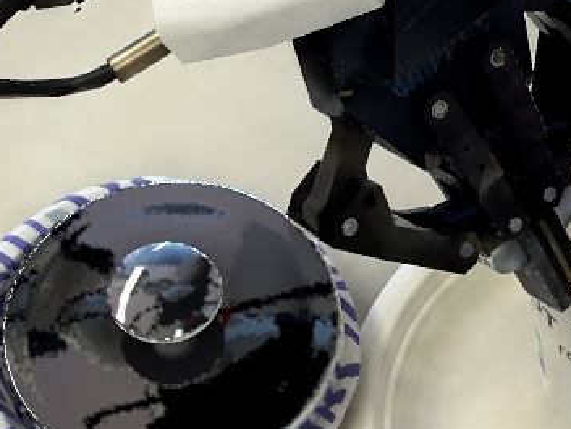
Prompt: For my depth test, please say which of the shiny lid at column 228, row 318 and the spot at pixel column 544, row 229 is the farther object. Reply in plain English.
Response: It would be the shiny lid at column 228, row 318.

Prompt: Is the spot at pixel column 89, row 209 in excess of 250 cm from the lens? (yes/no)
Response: No

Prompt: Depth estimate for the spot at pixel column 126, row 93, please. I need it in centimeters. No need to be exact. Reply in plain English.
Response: Close to 118 cm.

